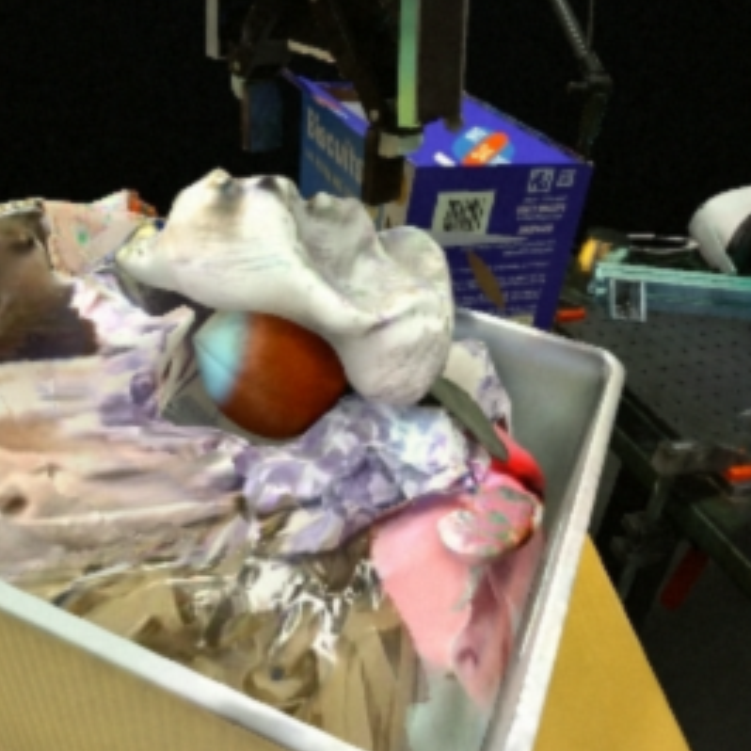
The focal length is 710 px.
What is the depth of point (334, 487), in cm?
33.2
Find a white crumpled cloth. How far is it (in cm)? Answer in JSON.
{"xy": [323, 272], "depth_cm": 36.3}
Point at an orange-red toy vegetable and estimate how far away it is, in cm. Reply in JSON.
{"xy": [261, 385], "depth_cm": 34.2}
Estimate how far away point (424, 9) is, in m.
0.277
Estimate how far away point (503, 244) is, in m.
0.548
